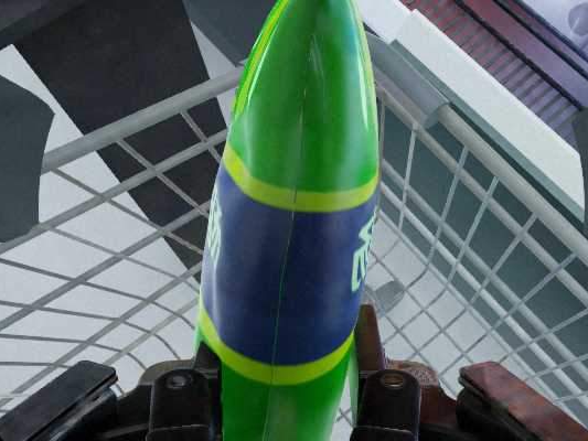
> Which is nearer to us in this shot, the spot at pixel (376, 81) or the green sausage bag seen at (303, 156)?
green sausage bag seen at (303, 156)
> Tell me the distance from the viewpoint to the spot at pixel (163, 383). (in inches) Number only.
5.8
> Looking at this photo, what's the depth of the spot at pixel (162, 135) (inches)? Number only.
23.9
